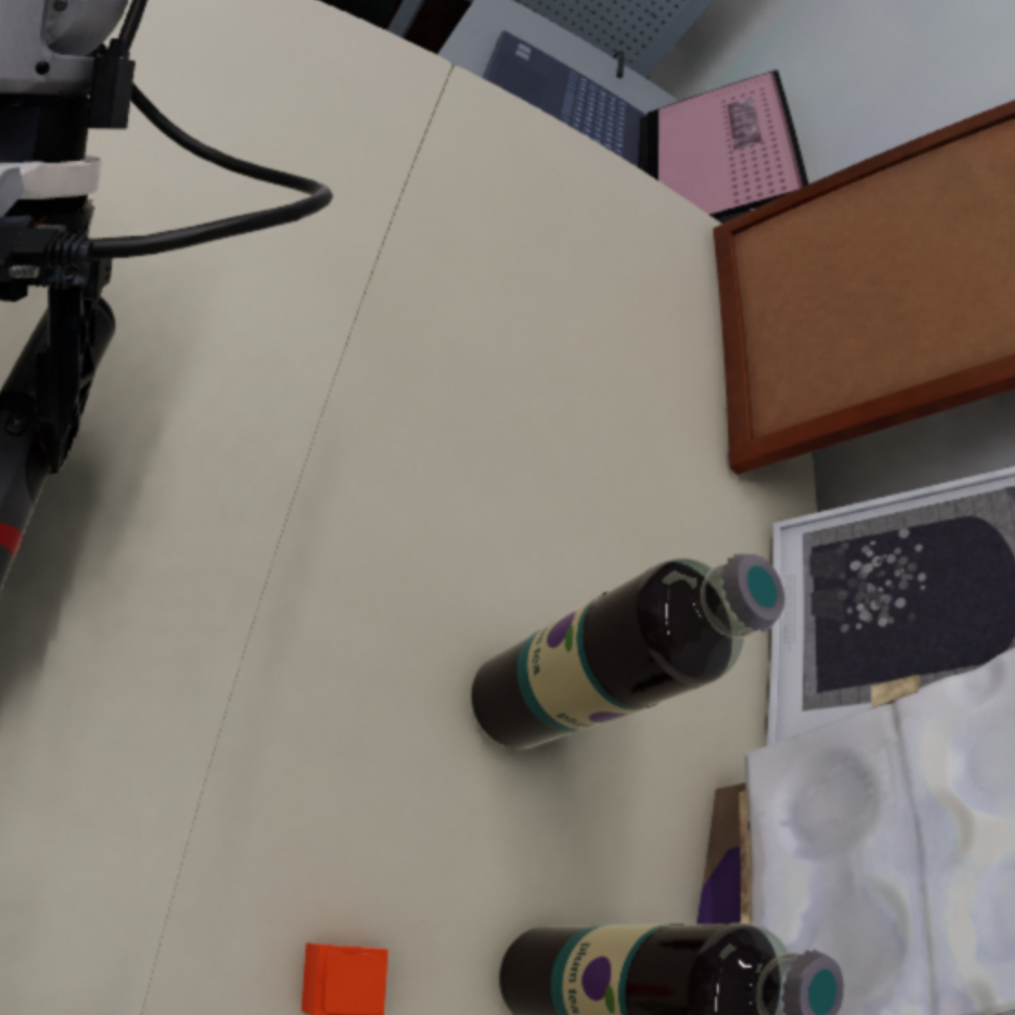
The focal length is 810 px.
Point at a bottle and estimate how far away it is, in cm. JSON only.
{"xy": [664, 622], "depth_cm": 28.6}
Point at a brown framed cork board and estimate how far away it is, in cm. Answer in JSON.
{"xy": [982, 309], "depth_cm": 43.6}
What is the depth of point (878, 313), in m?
0.507
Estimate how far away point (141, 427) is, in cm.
38.8
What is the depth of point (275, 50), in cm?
52.9
